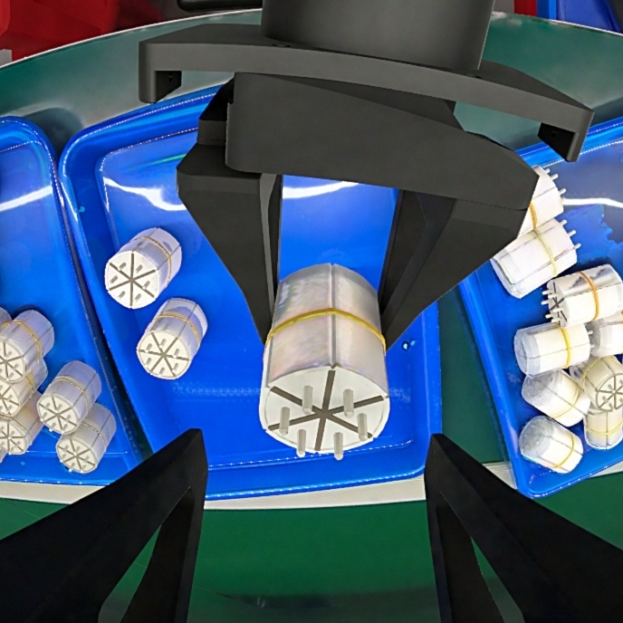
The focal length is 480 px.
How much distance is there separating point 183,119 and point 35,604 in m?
0.308

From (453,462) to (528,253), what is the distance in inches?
10.18

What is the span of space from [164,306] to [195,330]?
3.3 centimetres

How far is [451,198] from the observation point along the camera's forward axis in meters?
0.104

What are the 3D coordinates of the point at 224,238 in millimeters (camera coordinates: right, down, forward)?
(-22, -18, 116)

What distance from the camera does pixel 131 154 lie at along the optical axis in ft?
1.037

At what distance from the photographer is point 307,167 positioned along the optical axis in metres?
0.099

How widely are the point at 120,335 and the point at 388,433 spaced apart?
24.5 centimetres

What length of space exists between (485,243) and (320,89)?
5.3 centimetres

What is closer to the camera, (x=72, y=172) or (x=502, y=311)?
(x=72, y=172)

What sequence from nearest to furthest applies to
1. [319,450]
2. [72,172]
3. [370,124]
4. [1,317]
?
[370,124] → [319,450] → [72,172] → [1,317]

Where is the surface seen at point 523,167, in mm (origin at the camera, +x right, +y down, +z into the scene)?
(47, -33, 97)

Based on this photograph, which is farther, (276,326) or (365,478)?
(365,478)

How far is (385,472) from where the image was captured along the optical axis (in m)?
0.406

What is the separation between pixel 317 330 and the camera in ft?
0.457

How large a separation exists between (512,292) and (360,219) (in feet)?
0.394

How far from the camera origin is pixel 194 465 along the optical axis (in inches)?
3.98

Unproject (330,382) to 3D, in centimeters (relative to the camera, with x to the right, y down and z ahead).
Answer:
(0.5, 2.0, 13.1)

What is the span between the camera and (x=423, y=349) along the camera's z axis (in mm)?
358

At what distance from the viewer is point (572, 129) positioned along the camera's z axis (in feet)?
0.292

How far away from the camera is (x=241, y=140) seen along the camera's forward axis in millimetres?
95

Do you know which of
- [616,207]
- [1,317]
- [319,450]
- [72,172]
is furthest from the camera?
[1,317]

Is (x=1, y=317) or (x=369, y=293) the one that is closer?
(x=369, y=293)
